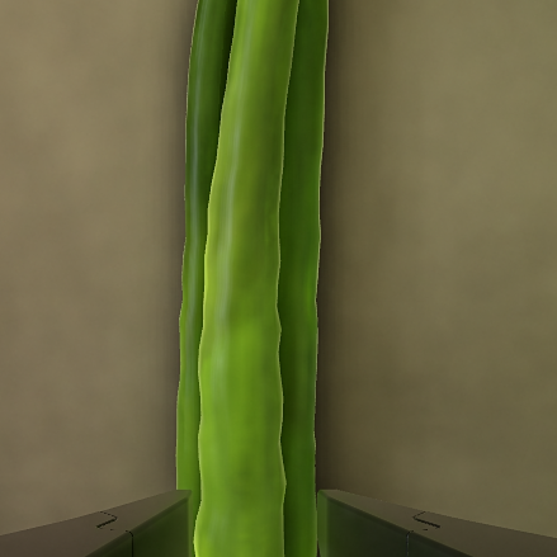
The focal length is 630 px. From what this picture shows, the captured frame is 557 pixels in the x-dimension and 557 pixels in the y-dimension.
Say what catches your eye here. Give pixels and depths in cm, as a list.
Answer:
- long green strip (229, 482): 14.5 cm

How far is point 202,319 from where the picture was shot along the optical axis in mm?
150

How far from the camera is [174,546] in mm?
110

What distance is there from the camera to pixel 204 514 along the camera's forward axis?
15.2cm

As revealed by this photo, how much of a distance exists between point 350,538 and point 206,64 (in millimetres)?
99

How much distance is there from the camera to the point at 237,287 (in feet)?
0.444

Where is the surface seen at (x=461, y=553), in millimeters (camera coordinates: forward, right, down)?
(73, 20, 30)

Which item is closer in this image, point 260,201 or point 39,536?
point 39,536

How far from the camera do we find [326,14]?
0.139m

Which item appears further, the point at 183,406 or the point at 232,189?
the point at 183,406

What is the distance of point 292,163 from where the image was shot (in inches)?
5.58

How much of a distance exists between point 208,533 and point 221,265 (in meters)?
0.064

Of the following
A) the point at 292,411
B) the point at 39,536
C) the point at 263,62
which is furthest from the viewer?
the point at 292,411

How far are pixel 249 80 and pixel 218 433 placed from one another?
0.077 metres

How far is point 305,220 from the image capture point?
14.6 cm

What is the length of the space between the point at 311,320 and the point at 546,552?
0.084m

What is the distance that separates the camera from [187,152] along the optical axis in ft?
0.472

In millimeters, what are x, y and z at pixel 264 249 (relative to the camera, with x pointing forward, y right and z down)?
(135, -3, -6)
